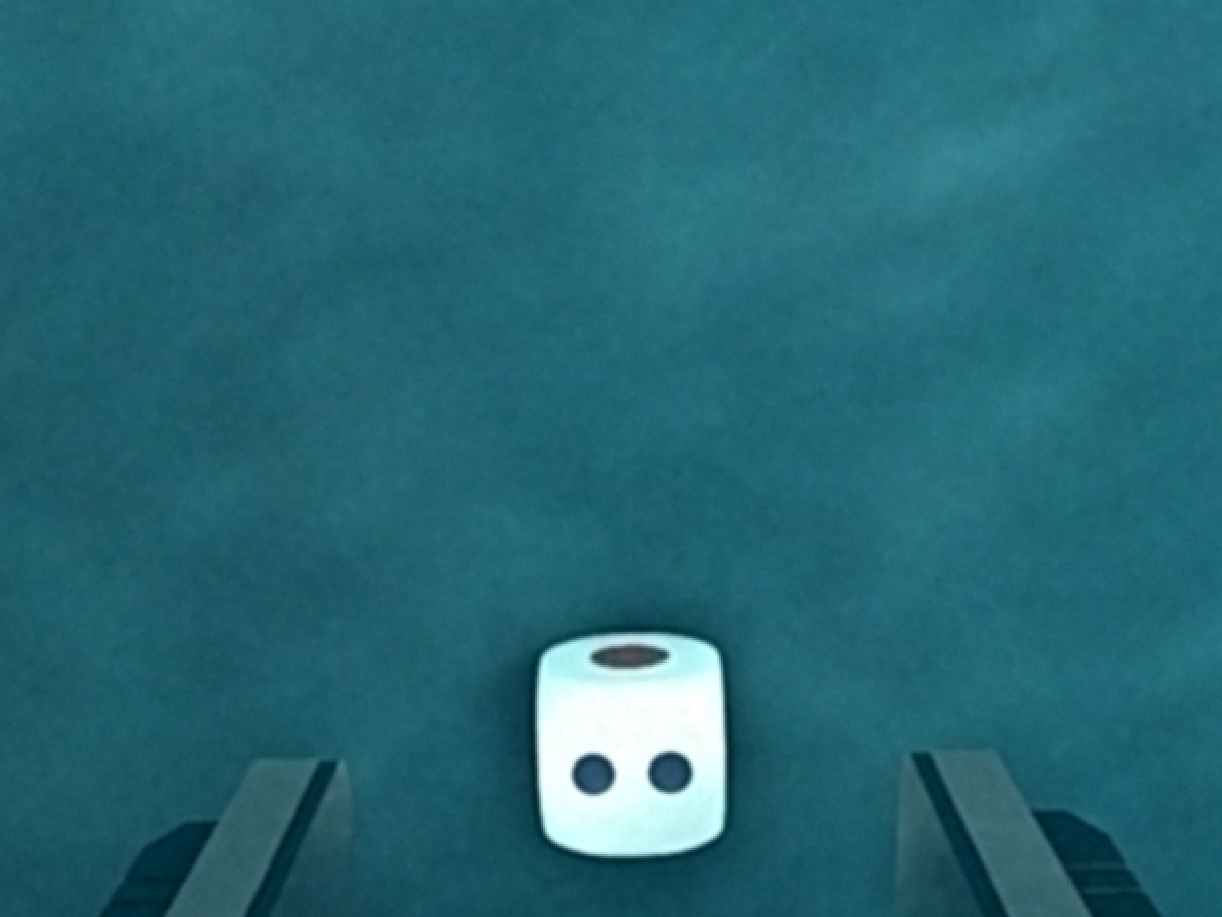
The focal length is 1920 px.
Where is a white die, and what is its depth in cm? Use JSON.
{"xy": [617, 758], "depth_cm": 17.7}
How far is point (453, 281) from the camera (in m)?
0.18
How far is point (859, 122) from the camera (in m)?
0.17
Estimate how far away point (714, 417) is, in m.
0.18
